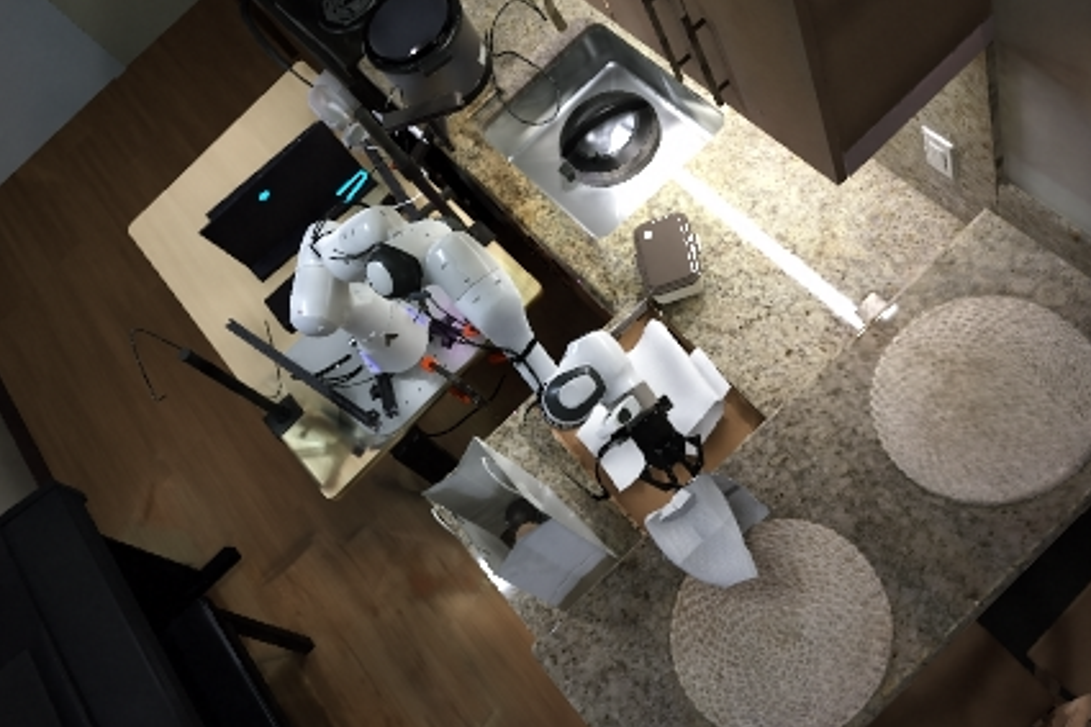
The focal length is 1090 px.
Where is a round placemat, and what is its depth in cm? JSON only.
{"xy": [804, 682], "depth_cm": 180.3}
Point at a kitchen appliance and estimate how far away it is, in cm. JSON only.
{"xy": [455, 60], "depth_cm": 261.2}
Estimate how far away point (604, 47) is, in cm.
278.4
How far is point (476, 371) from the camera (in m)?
3.460
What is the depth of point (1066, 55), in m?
1.506
